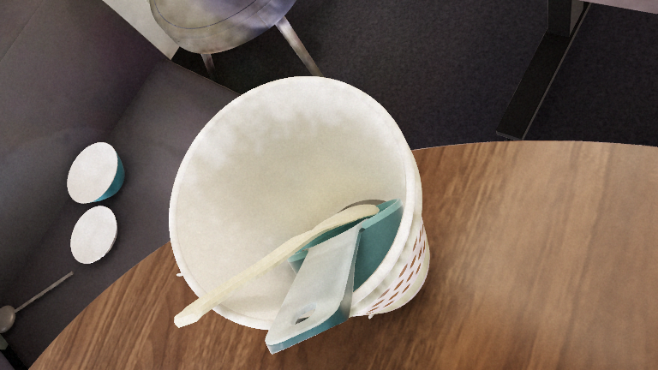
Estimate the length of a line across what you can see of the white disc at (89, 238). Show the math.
Real size ≈ 14.9 cm
Endpoints: (73, 255), (113, 215)
Size in the image = sqrt((113 - 73)^2 + (255 - 215)^2) = 57 px
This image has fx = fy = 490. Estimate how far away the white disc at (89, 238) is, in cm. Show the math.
Distance from the camera = focal length * real size / size in the image = 490 * 14.9 / 57 = 128.1 cm
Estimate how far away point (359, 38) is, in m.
1.679
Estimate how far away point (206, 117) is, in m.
1.321
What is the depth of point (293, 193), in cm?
23.7
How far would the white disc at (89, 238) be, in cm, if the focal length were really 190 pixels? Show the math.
Distance from the camera = focal length * real size / size in the image = 190 * 14.9 / 57 = 49.7 cm
